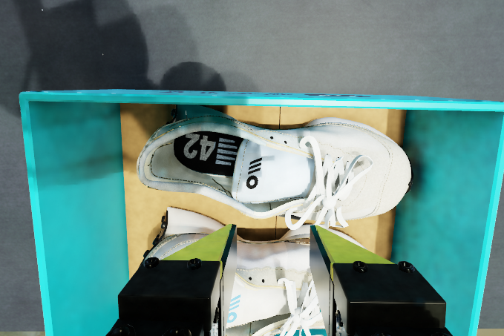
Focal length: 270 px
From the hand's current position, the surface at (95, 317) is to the left.
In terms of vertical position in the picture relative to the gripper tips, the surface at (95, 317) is further down.
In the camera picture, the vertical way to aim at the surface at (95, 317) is down.
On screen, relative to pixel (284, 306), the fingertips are higher.
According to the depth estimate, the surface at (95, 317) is 302 millimeters from the camera.
